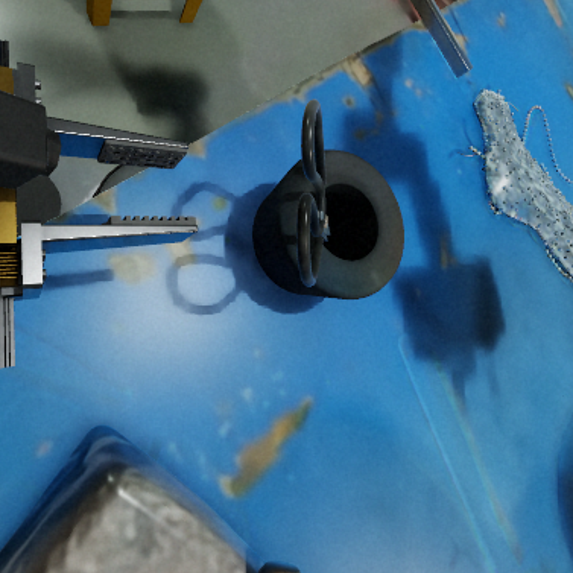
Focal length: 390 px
What's the camera's distance to the black scissors located at (312, 142) in cm? Roughly is fine. Number only.
19

is the surface at (151, 392) nearer to camera compared to the surface at (315, 34)
(Y/N)
Y

Estimate the camera's range to the surface at (379, 87). In cm, please. Roughly is fine. Number only.
43

